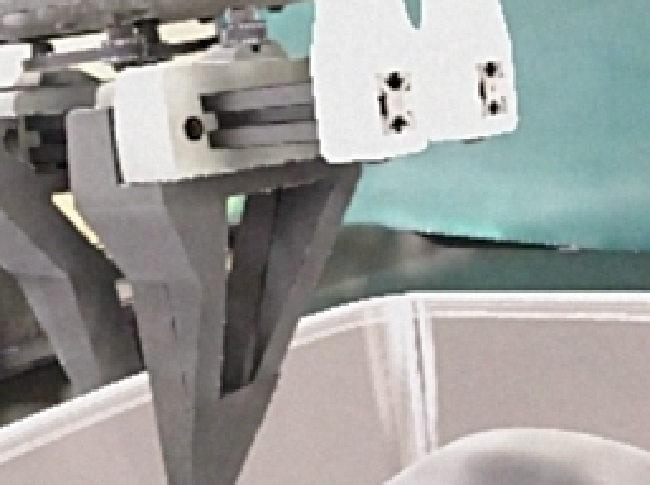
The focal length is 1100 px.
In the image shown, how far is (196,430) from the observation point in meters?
0.220

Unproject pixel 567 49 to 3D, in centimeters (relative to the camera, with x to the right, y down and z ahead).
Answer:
(17.6, -14.0, 78.5)

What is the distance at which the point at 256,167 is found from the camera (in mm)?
209

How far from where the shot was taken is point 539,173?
80.7 cm

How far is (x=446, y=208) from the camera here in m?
0.852

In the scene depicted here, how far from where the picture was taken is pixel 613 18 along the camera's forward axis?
2.493ft

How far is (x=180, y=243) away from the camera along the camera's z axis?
0.197m

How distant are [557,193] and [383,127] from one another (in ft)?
2.124

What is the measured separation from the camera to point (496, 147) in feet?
2.724

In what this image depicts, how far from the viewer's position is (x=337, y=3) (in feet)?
0.562

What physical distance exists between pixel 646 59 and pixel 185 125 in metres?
0.622

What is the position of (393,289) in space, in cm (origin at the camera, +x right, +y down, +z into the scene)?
(4.6, 3.1, 73.2)

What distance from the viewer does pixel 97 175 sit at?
7.82 inches

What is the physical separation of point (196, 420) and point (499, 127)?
8.3 centimetres

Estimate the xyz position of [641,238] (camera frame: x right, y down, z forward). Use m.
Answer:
(0.222, -0.003, 0.759)
